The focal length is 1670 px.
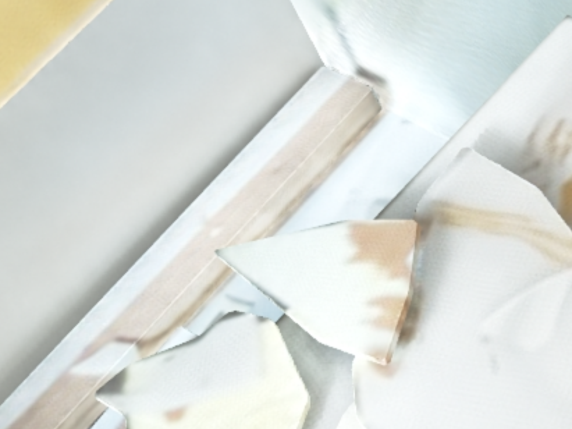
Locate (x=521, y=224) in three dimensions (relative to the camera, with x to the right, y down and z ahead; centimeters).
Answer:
(5.5, 0.2, 38.8)

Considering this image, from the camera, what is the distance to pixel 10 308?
770 mm

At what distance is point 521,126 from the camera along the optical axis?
41.2 centimetres

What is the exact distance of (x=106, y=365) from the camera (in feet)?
2.50

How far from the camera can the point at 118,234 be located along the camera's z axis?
795mm

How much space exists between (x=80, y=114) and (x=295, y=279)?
363 millimetres

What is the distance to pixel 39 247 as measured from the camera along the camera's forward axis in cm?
76.7

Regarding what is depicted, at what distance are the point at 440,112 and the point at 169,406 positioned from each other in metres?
0.40

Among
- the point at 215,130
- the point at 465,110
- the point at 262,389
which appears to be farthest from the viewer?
the point at 215,130

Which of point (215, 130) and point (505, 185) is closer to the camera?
point (505, 185)

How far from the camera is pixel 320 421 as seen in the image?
0.38 metres

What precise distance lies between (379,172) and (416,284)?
0.41m

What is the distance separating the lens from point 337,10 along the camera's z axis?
769mm

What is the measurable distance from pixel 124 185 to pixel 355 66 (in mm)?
126

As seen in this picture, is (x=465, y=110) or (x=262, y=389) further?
(x=465, y=110)

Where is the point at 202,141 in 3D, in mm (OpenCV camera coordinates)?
(-40, -35, 805)

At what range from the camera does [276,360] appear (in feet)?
1.29
